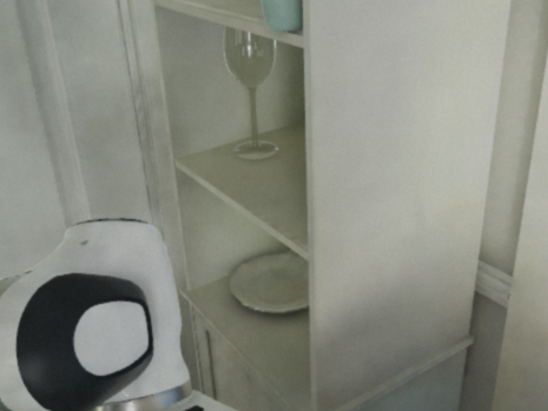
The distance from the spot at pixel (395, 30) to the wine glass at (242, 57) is 287 mm.
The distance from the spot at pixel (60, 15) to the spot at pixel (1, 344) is 745 mm.
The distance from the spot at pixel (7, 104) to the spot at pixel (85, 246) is 645 mm.
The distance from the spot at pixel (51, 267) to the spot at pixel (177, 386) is 134 mm.
